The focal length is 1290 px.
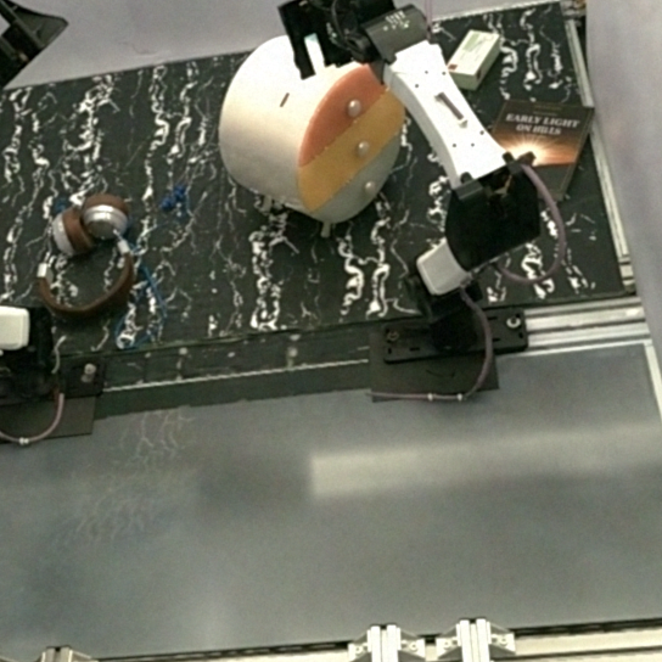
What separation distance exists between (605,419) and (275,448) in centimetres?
43.3

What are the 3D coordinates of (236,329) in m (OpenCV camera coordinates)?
(-0.140, -0.003, 1.906)

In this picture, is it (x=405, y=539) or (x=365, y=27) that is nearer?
(x=365, y=27)

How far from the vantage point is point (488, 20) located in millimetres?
2312

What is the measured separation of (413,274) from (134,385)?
1.453 feet

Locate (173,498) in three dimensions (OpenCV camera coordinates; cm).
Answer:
(-21.1, 22.5, 171.6)

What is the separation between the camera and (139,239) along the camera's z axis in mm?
2074

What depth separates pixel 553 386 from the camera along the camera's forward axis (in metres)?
1.747

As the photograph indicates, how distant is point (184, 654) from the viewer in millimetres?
1561

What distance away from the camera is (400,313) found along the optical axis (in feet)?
6.156

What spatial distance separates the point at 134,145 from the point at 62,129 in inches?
6.28

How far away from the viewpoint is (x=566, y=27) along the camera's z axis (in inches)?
90.31

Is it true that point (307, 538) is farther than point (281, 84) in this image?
No

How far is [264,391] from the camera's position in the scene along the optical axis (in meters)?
1.818

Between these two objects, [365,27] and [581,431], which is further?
[581,431]

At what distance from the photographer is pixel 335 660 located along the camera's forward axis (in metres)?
1.535

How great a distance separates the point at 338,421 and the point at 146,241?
509mm
